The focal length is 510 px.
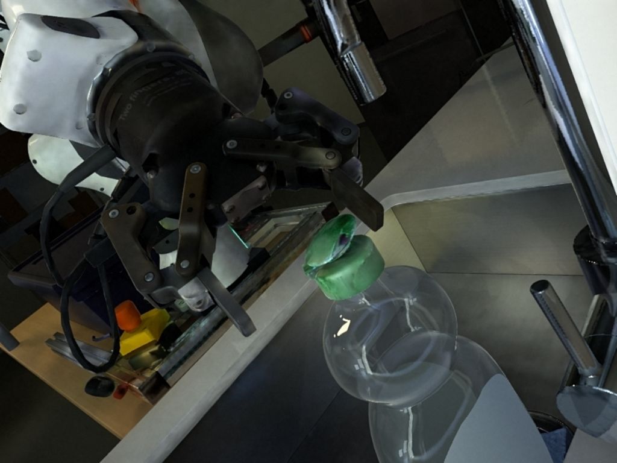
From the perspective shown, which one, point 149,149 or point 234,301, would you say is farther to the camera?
point 149,149

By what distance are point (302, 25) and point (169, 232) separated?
0.73 m

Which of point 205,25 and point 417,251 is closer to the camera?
point 205,25

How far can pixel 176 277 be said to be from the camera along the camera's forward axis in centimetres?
26.4

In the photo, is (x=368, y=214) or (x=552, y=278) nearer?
(x=368, y=214)

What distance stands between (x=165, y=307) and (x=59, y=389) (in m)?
0.94

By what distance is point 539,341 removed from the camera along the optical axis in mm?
647

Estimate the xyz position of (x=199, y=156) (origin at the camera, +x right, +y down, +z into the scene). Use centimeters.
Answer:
(-6.4, -4.4, 30.1)

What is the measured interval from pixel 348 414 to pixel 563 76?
1.871ft

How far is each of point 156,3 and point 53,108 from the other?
21.7 centimetres

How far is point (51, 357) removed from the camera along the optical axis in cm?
126.3

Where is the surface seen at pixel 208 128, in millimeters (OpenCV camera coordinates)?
(-60, -62, 309)

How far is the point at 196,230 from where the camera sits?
10.66 inches

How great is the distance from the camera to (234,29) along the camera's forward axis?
0.45m

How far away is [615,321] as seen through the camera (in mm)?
283

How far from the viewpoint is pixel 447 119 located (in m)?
1.00

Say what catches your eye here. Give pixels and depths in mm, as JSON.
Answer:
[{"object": "faucet handle", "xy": [589, 401], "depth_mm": 266}]

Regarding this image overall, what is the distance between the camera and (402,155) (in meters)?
0.96
